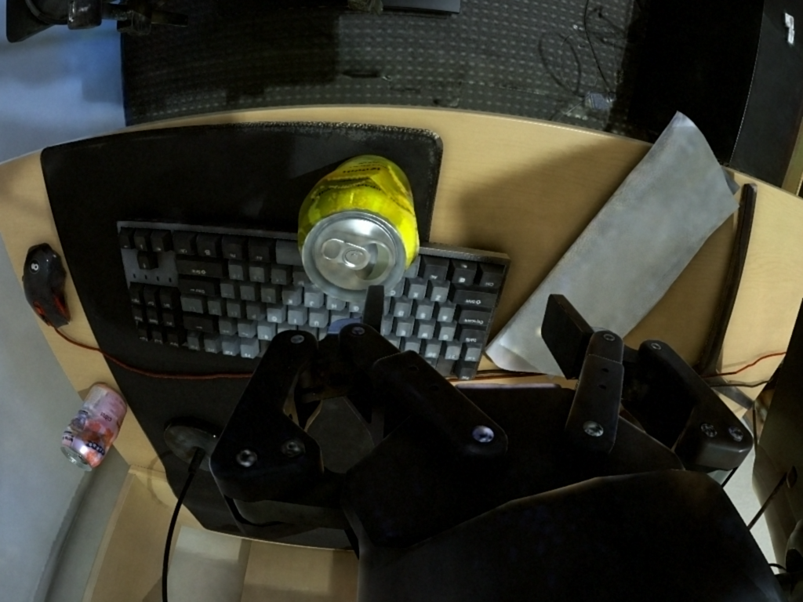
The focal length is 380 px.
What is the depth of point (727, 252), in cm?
32.4
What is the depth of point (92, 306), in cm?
35.0
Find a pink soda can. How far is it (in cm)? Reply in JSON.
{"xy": [93, 446], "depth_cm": 36.0}
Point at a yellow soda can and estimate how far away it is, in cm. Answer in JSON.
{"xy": [368, 208], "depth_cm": 18.2}
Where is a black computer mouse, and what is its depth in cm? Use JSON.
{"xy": [41, 262], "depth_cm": 29.1}
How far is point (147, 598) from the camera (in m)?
0.481
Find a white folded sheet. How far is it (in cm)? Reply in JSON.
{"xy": [663, 190], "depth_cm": 26.5}
